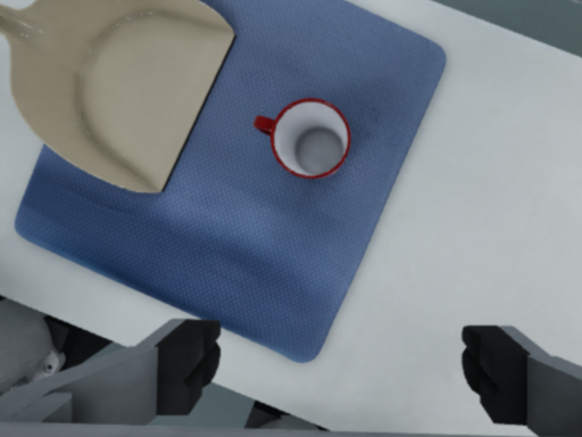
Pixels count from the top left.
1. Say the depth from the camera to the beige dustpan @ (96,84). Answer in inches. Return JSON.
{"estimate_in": 14}
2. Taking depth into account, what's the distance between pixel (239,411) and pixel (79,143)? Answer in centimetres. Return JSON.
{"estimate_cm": 125}
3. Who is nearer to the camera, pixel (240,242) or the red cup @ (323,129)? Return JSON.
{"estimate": "red cup @ (323,129)"}
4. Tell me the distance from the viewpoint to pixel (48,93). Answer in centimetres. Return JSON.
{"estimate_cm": 33}
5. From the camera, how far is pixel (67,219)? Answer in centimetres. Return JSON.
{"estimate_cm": 39}
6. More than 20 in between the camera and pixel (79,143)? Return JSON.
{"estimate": false}
